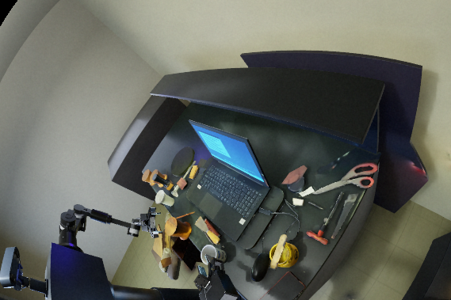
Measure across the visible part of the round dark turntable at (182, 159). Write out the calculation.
Real size ≈ 19.1 cm
Opposite edges: (174, 175), (190, 147)
Apparent size = √((190 − 174)² + (175 − 147)²) = 32 px
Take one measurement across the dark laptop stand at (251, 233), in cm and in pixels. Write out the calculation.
Real size ≈ 14.9 cm
Opposite edges: (242, 247), (266, 214)
Apparent size = √((266 − 242)² + (247 − 214)²) = 41 px
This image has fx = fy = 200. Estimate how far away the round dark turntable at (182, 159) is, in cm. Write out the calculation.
Depth = focal length × real size ÷ apparent size = 200 × 19.1 ÷ 32 = 119.4 cm
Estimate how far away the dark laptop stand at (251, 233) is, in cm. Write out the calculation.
Depth = focal length × real size ÷ apparent size = 200 × 14.9 ÷ 41 = 72.7 cm
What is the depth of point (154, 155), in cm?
141.9
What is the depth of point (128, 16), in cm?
94.7
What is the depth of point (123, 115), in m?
1.82
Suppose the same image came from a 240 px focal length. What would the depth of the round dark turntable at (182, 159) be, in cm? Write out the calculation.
Depth = focal length × real size ÷ apparent size = 240 × 19.1 ÷ 32 = 143.2 cm
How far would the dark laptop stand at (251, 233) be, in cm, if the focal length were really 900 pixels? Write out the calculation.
Depth = focal length × real size ÷ apparent size = 900 × 14.9 ÷ 41 = 327.1 cm
